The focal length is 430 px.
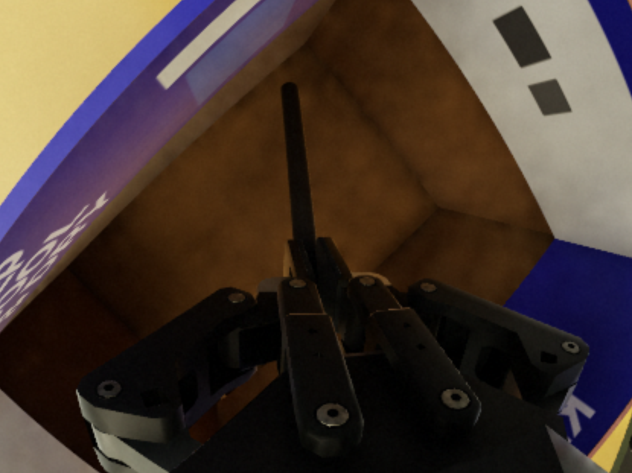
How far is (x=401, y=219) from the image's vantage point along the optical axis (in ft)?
1.028

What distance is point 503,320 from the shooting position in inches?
4.49

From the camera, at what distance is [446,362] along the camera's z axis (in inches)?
3.56

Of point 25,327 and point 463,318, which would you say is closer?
point 463,318

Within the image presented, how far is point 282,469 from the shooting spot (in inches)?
2.71

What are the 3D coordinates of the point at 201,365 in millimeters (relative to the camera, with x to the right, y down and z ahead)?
(-28, 33, 104)

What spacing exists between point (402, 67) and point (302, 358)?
154 mm

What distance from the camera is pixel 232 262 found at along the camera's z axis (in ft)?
0.960

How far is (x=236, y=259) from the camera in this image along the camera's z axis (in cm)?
29.3

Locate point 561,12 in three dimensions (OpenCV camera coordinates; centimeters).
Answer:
(6.5, -5.6, 8.9)

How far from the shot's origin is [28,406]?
148mm

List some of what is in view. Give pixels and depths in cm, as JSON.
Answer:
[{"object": "black pen", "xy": [290, 105], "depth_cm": 20.8}]

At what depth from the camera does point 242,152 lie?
0.277 metres

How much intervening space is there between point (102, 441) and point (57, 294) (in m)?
0.193

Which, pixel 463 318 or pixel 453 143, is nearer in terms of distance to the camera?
pixel 463 318

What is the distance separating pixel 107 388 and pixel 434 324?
0.308 feet

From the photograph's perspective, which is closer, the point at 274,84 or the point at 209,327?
the point at 209,327

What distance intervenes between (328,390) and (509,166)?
5.59 inches
